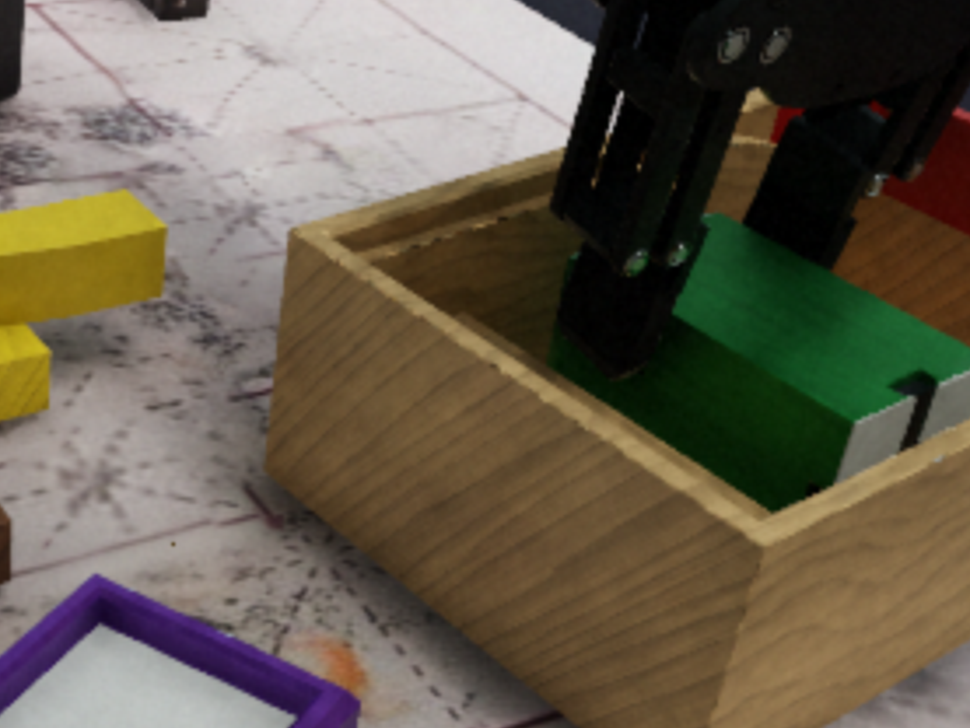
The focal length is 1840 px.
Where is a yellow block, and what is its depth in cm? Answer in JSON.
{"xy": [85, 246], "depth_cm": 35.0}
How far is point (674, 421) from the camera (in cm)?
32.2
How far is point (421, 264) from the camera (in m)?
0.327
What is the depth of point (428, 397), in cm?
29.7
